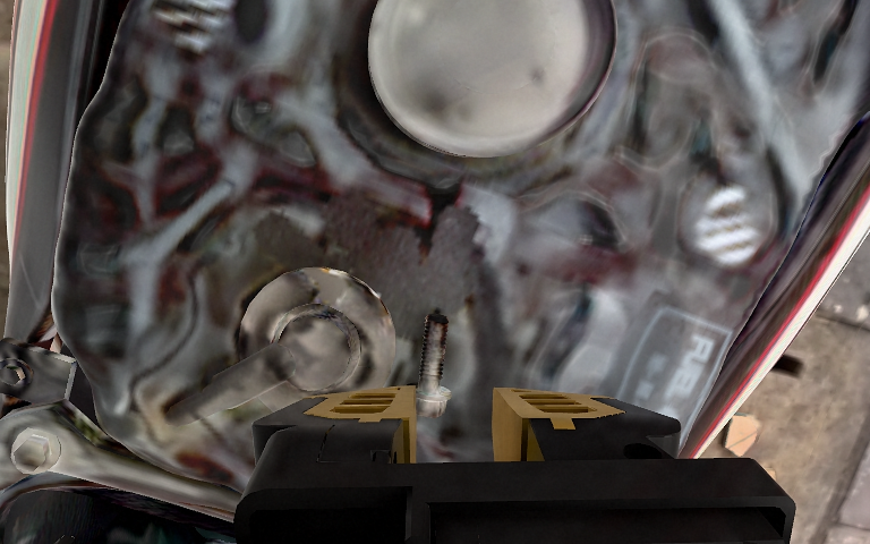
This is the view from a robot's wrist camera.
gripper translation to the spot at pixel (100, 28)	Left: 9.4 centimetres, up: 10.3 centimetres and forward: 1.8 centimetres
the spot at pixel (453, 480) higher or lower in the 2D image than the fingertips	Lower
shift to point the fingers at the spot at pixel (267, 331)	Left: 5.5 centimetres and up: 1.8 centimetres
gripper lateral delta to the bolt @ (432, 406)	Left: 0.6 centimetres
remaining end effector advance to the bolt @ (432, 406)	0.7 centimetres
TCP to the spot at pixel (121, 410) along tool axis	1.8 centimetres
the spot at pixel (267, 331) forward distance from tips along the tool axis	1.6 centimetres
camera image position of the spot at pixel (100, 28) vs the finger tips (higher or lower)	Higher
